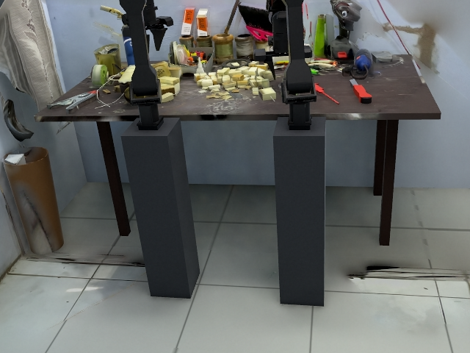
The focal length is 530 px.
(1) Would the tall brown cylinder make it through a 6cm-wide passage?
Solution: No.
(2) Quick check: how far is the tall brown cylinder at pixel (32, 192) from the green cone at pixel (320, 31)?
Solution: 123cm or so.
(3) Does the cream block at pixel (269, 93) or the cordless drill sit farther from the camera?
Solution: Looks like the cordless drill.
(4) Estimate the true distance between the cordless drill at pixel (346, 47) and the cream block at pixel (269, 93).
Solution: 48cm
(5) Please, the length of the tall brown cylinder?
Solution: Looks like 42cm.
